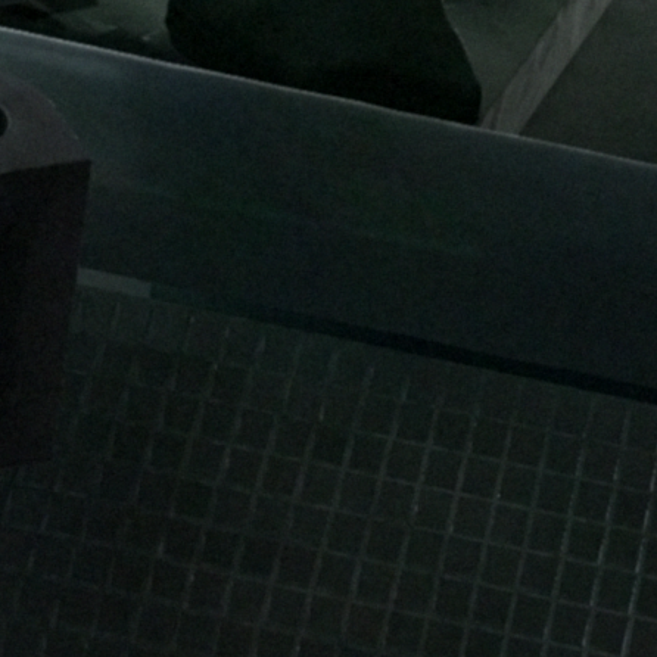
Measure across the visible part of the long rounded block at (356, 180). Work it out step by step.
True span ≈ 18.5 cm
Edges: (327, 318), (372, 106)
Span in the image = √((372 − 327)² + (318 − 106)²) = 217 px
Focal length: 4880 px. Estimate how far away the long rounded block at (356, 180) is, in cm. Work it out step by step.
Distance from the camera = focal length × true span / span in the image = 4880 × 18.5 / 217 = 416.0 cm
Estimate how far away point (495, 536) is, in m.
4.041
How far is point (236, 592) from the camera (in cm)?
389.4
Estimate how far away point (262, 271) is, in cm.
416.3
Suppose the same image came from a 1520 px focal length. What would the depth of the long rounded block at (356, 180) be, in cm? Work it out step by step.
Distance from the camera = focal length × true span / span in the image = 1520 × 18.5 / 217 = 129.6 cm
